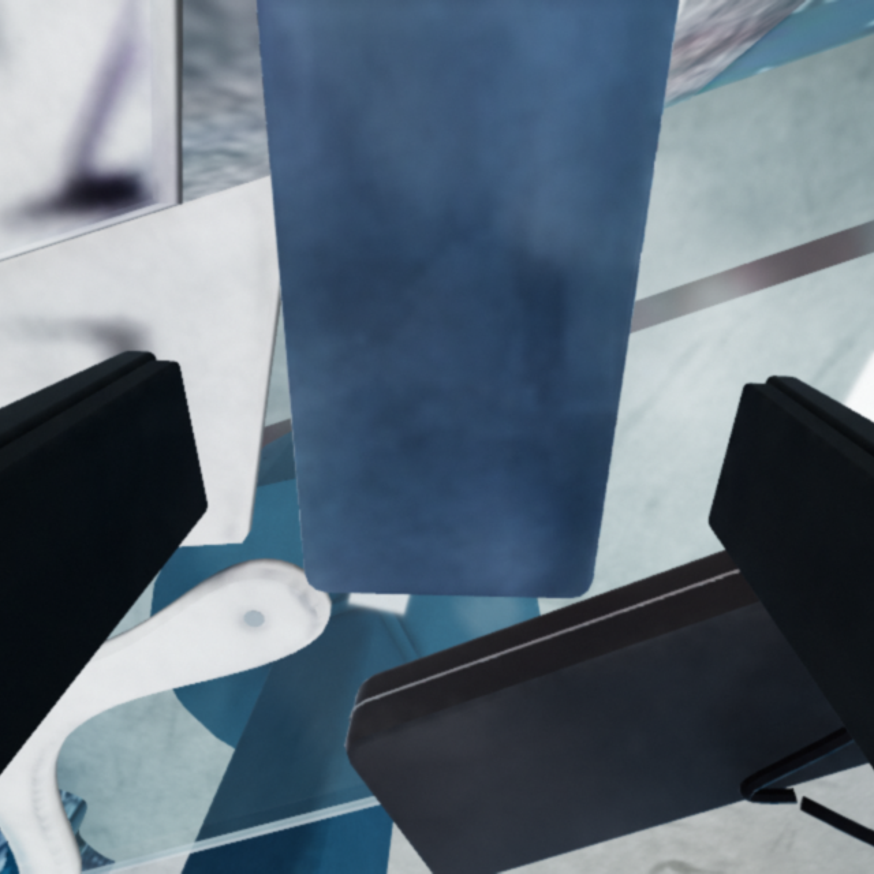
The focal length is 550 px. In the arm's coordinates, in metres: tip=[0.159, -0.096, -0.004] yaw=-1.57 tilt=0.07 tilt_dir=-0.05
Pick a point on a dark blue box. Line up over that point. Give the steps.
Dark blue box: at (437, 358)
Spot straight below the gripper: (465, 384)
Gap right in the picture ≈ -0.006 m
Gap up in the picture ≈ 0.005 m
Picture right, in the arm's axes = (cos(yaw), sin(yaw)) = (cos(-1.57), sin(-1.57)) = (0.001, -1.000)
Picture up, in the arm's axes = (-sin(yaw), cos(yaw)) = (1.000, 0.001)
Move = gap right · picture right + gap up · picture up = -0.006 · (0.001, -1.000) + 0.005 · (1.000, 0.001) = (0.005, 0.006) m
Target = tip + move = (0.159, -0.096) + (0.005, 0.006) = (0.164, -0.090) m
Length of the move = √(0.005² + 0.006²) = 0.008 m
Lined up already (within 0.02 m)? 0.008 < 0.02, so yes
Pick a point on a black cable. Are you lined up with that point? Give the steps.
Black cable: at (776, 772)
Spot straight below the gripper: (465, 384)
Gap right in the picture ≈ 0.074 m
Gap up in the picture ≈ -0.087 m
Picture right, in the arm's axes = (cos(yaw), sin(yaw)) = (cos(-1.57), sin(-1.57)) = (0.001, -1.000)
Picture up, in the arm's axes = (-sin(yaw), cos(yaw)) = (1.000, 0.001)
Move = gap right · picture right + gap up · picture up = 0.074 · (0.001, -1.000) + (-0.087) · (1.000, 0.001) = (-0.087, -0.074) m
Target = tip + move = (0.159, -0.096) + (-0.087, -0.074) = (0.072, -0.170) m
Length of the move = √((-0.087)² + (-0.074)²) = 0.114 m
Lined up (within 0.02 m)? 0.114 ≥ 0.02, so no
